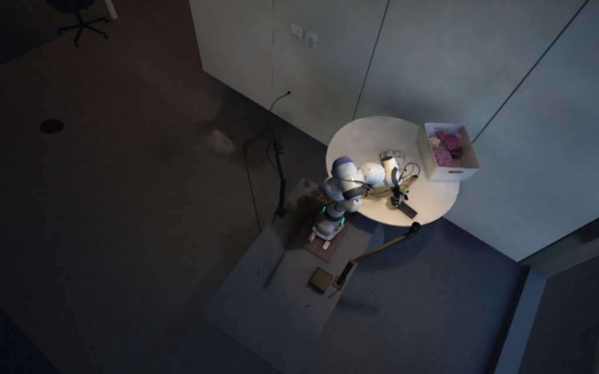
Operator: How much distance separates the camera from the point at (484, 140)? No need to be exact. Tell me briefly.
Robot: Its depth is about 2.5m.
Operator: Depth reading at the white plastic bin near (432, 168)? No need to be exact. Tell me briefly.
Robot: Roughly 2.2m from the viewpoint.
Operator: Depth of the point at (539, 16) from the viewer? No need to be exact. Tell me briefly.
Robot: Looks like 1.8m.
